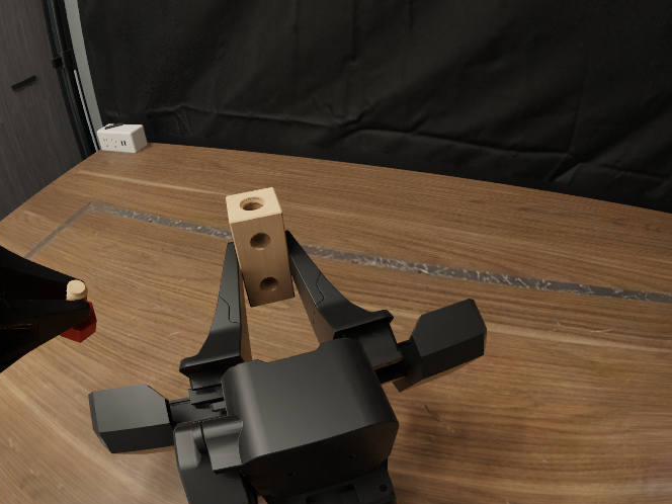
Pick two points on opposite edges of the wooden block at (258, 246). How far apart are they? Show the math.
Actual span: about 2.6 cm
Edge pixels: (235, 252), (286, 241)
Span in pixels = sqrt((286 - 235)^2 + (252 - 241)^2) = 52 px
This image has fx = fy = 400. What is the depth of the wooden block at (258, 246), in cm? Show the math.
Depth = focal length * actual span / span in pixels = 400 * 2.6 / 52 = 20.0 cm
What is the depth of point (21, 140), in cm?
136.8
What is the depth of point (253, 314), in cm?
42.8
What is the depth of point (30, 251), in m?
0.522
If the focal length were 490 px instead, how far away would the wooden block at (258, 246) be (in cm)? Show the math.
Depth = focal length * actual span / span in pixels = 490 * 2.6 / 52 = 24.5 cm
